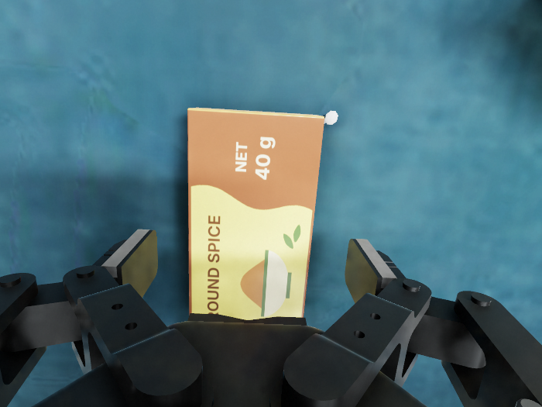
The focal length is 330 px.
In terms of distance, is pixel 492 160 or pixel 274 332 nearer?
pixel 274 332

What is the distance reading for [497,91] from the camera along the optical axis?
6.38 inches

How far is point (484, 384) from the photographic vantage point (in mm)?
83

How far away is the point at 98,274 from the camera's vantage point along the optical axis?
10.1 centimetres

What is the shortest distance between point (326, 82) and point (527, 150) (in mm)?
109

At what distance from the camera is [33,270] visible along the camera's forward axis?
18.3 centimetres

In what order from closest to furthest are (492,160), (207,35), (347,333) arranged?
(347,333) → (207,35) → (492,160)

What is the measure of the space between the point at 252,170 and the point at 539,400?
117mm

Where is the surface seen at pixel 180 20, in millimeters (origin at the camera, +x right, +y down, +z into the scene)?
(-41, -83, 149)

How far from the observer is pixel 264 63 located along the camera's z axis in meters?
0.156

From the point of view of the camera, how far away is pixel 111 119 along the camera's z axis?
16.1cm

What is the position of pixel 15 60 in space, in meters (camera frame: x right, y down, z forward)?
(-0.119, -0.067, 0.152)

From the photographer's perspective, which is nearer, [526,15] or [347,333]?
[347,333]

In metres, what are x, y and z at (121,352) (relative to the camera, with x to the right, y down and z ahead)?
(-0.028, 0.028, 0.061)

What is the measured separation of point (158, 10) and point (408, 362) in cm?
17.0

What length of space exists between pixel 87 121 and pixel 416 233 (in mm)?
180

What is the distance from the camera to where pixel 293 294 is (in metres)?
0.169

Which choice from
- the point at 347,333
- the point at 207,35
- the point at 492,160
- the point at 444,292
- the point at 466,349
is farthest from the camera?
the point at 444,292

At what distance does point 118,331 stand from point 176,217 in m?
0.110

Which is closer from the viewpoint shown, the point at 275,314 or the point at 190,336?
the point at 190,336

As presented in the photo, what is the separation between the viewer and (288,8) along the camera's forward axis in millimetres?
149

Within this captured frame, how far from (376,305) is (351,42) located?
0.122m

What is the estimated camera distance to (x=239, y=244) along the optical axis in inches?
6.31
